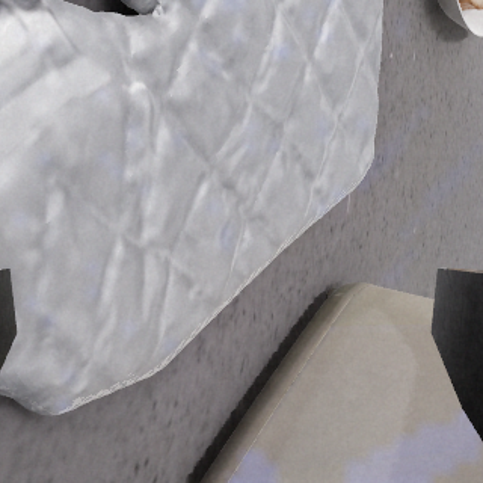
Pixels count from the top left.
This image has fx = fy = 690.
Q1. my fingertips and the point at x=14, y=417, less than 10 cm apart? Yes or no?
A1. No

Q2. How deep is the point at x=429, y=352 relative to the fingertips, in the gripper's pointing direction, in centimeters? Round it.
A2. About 19 cm.

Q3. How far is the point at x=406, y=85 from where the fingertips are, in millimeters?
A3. My estimate: 353 mm.

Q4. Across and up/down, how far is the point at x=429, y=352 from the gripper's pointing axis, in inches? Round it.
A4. The sideways and vertical offset from the gripper's axis to the point at x=429, y=352 is 4 in to the right and 5 in down.

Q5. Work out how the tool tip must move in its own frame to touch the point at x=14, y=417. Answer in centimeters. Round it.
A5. It's 7 cm to the left, 8 cm down and 9 cm forward in the gripper's frame.

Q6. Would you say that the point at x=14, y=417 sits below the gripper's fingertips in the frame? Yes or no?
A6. Yes.

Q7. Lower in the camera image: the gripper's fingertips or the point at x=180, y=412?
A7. The point at x=180, y=412 is lower in the camera image.

